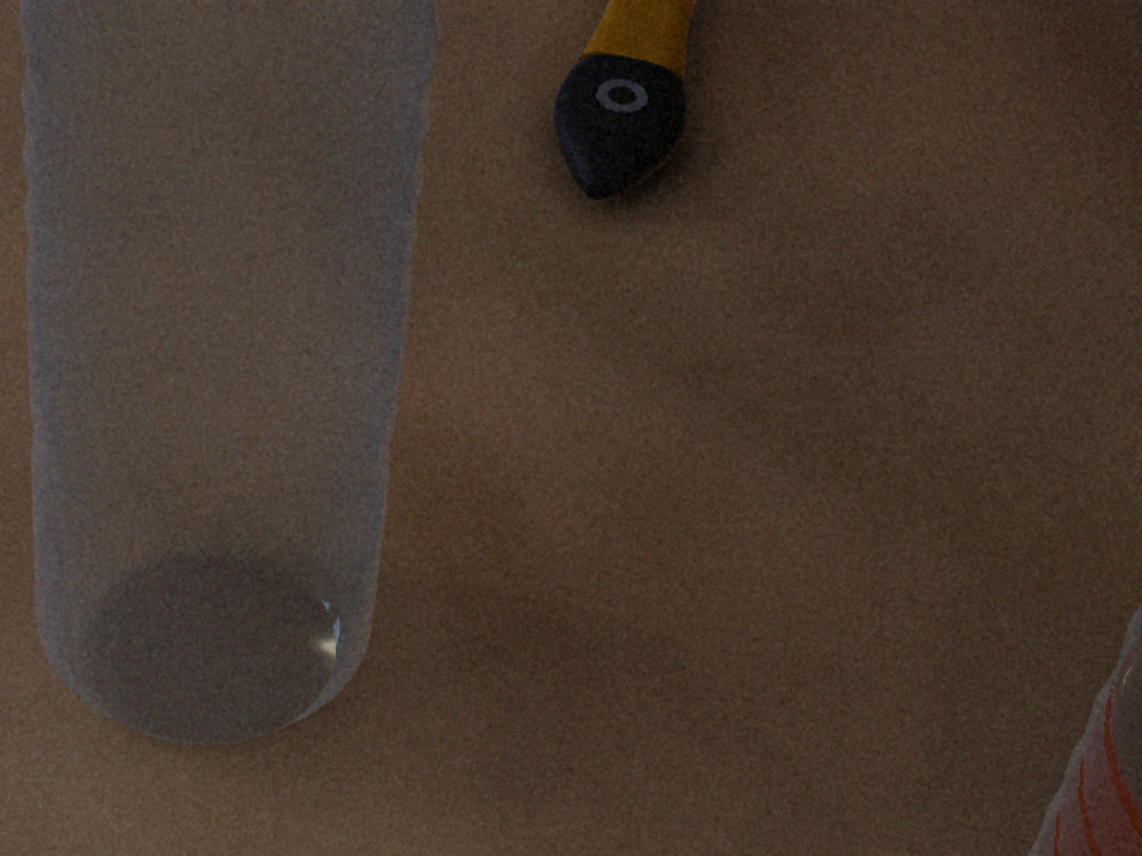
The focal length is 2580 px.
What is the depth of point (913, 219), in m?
0.522
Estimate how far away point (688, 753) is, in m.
0.422
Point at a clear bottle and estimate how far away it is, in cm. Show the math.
Location: (285, 274)
Opposite edges: (29, 372), (401, 372)
Size in the image = 401 - 29 = 372 px
True size: about 5.3 cm
Distance from the camera = focal length * true size / size in the image = 2580 * 5.3 / 372 = 36.8 cm
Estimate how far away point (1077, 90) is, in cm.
55.7
